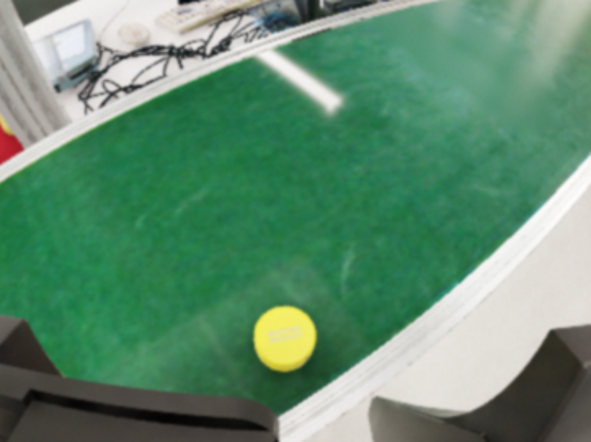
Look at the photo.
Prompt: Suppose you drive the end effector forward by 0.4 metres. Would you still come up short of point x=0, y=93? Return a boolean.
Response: false

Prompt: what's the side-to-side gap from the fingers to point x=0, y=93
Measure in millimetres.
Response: I'd say 272 millimetres left.

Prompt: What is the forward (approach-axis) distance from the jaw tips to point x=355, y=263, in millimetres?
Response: About 94 millimetres.

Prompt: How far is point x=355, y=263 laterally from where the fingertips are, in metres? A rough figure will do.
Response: My estimate is 0.04 metres right.

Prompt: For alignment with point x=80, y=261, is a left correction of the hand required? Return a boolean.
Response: true

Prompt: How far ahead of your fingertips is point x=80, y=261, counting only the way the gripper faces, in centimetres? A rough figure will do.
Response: Approximately 9 centimetres.

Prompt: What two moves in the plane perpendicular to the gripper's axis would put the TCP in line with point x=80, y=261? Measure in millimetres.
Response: The gripper should go 130 millimetres left and 16 millimetres up.

